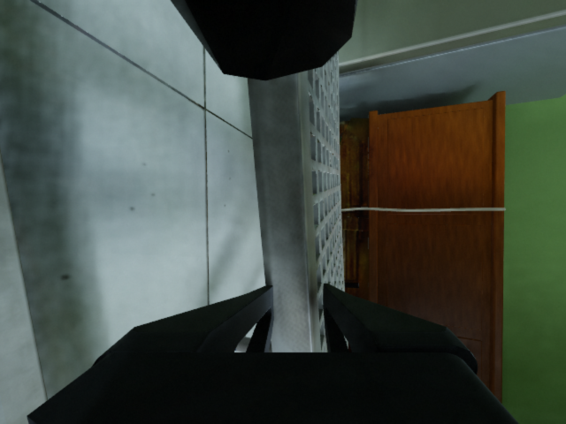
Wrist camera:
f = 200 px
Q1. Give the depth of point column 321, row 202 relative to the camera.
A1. Approx. 14.0 cm.

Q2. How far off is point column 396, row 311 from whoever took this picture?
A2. Approx. 5.2 cm.

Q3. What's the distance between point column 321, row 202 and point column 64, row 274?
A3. Approx. 22.4 cm.

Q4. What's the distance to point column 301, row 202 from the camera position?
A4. Approx. 9.3 cm.

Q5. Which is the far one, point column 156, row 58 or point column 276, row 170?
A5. Point column 156, row 58.

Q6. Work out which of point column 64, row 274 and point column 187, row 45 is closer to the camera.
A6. Point column 64, row 274.

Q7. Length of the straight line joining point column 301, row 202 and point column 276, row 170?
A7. Approx. 1.9 cm.

